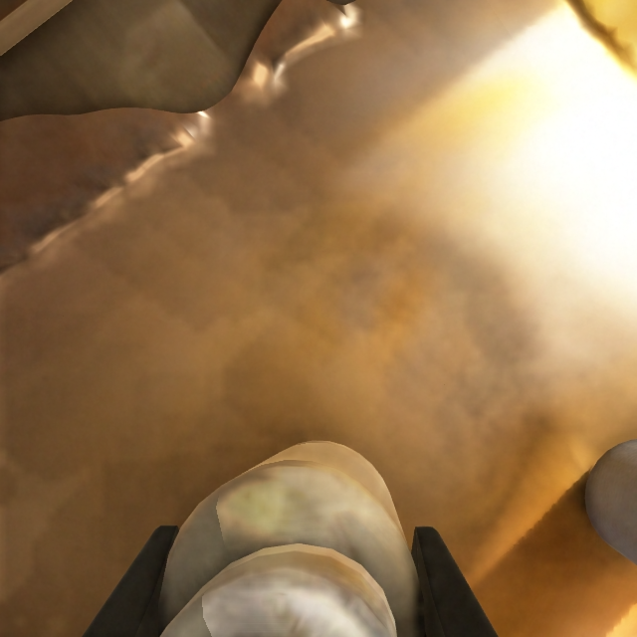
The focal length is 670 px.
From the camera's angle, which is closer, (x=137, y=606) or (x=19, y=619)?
(x=137, y=606)

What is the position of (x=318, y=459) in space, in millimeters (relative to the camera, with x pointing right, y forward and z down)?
(0, 125, 26)

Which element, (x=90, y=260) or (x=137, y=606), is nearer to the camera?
(x=137, y=606)

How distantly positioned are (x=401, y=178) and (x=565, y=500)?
125 millimetres

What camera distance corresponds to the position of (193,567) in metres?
0.088

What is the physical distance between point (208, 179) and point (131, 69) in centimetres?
5.2

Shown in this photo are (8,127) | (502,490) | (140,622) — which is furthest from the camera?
(502,490)

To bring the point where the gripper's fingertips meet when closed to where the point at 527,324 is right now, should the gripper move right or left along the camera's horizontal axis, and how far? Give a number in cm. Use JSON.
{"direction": "right", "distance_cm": 7.7}

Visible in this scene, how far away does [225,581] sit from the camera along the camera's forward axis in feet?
0.232

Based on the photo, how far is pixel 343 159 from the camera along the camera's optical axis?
0.242m

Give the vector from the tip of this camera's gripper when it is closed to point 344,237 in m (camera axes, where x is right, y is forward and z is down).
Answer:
(0.013, 0.127, -0.067)

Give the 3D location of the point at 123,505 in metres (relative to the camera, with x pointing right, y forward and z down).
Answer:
(-0.068, 0.234, 0.065)

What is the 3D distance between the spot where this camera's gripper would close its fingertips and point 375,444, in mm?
124

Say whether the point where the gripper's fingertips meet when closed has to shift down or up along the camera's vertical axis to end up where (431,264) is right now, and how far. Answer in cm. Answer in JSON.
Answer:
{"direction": "up", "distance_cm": 5.7}

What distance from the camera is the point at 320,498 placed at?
0.305ft

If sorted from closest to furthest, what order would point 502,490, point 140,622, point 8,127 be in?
point 140,622 < point 8,127 < point 502,490

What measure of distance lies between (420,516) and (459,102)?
14.7cm

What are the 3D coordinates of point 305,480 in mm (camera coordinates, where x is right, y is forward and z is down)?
(-2, 98, 24)

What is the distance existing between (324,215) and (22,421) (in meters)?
0.129

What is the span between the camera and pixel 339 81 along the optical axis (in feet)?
0.799

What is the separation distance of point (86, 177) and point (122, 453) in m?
0.097

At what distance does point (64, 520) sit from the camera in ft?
0.769

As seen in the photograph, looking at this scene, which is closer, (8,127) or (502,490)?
(8,127)

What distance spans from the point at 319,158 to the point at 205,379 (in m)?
0.089

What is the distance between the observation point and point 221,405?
0.236m

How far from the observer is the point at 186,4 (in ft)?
0.819

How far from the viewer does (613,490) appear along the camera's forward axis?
20.9 centimetres
